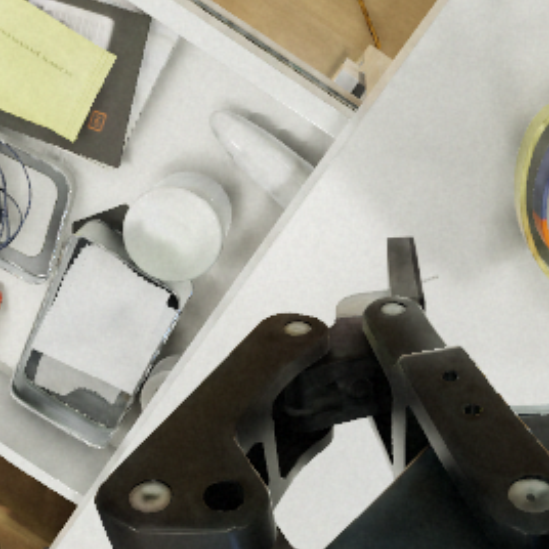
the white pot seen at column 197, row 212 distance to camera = 326 millimetres
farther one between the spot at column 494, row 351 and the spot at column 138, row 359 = The spot at column 138, row 359
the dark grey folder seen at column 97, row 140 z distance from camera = 353 millimetres
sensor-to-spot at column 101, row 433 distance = 441 millimetres
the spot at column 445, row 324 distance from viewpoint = 224 millimetres
